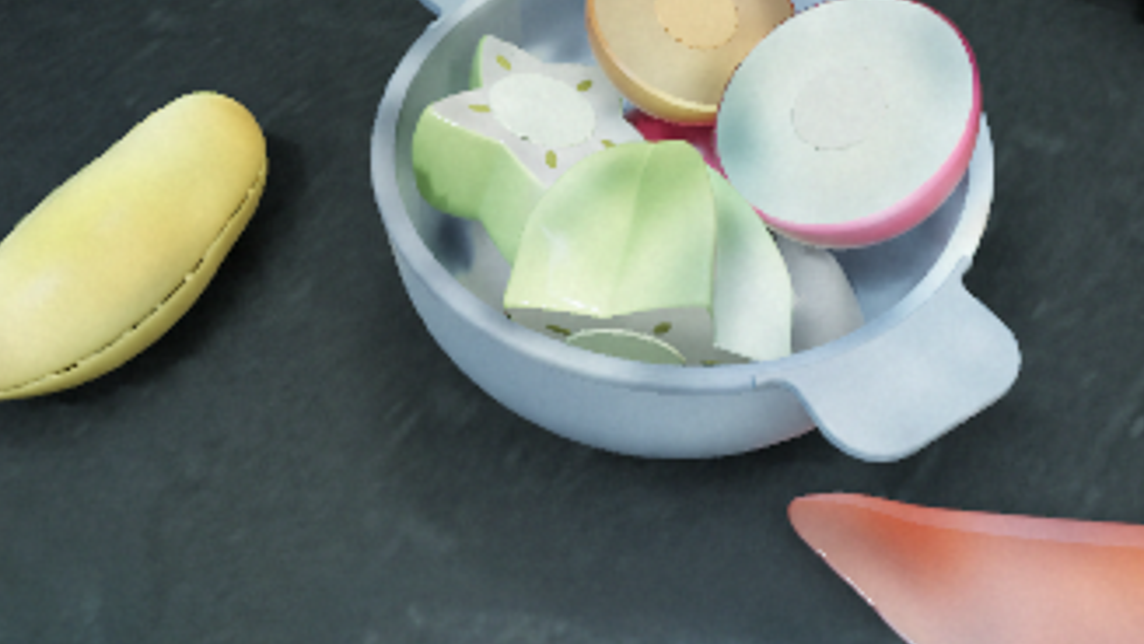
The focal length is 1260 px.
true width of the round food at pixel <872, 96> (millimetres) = 49
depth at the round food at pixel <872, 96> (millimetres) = 233
